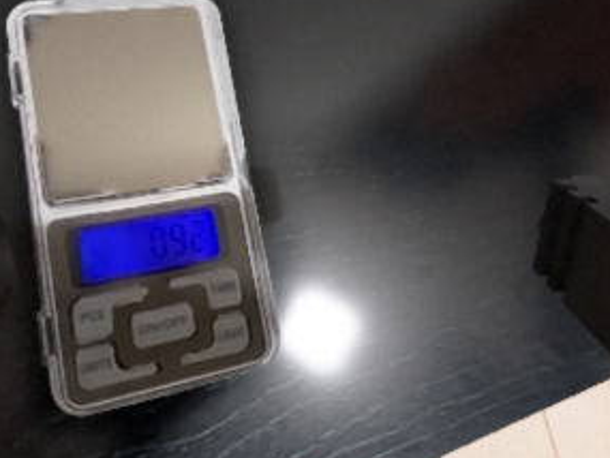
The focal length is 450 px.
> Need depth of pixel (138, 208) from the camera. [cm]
12 cm.
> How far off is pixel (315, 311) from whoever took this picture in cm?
15 cm.
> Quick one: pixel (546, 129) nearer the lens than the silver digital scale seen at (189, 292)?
Nope.
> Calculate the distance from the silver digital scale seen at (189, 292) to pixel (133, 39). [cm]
7 cm.
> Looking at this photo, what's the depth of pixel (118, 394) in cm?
12 cm.
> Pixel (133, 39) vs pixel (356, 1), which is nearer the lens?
Pixel (133, 39).
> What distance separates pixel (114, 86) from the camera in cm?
12 cm.
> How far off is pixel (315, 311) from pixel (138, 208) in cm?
7 cm.
